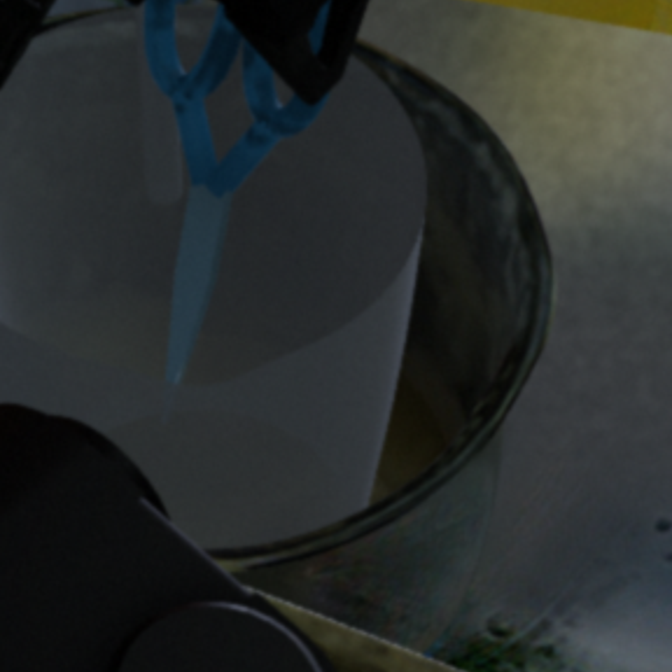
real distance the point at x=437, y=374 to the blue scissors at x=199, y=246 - 16.7 centimetres
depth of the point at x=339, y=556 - 116.9 centimetres
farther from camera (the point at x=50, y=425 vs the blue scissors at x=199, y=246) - The blue scissors at x=199, y=246
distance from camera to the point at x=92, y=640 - 75.6 centimetres
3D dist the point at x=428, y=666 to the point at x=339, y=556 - 9.0 centimetres
